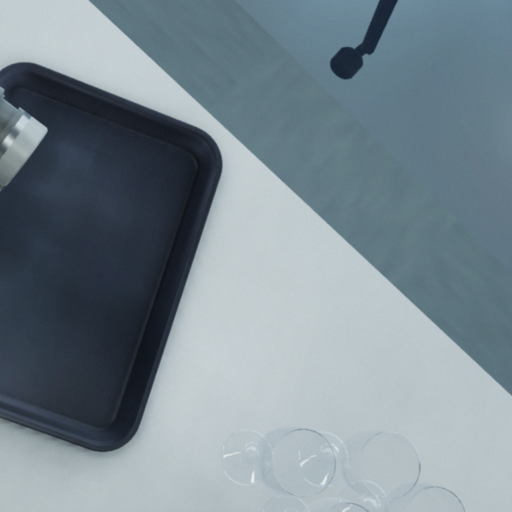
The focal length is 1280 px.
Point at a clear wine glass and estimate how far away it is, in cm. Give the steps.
Position in the image: (303, 463)
Endpoints: (278, 427), (278, 495)
Size in the image = 495 − 427 = 68 px
Actual size ≈ 7.1 cm
Distance from the camera = focal length × actual size / size in the image = 1280 × 7.1 / 68 = 133.6 cm
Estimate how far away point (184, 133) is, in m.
1.560
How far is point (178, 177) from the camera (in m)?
1.570
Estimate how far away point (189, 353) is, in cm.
154.3
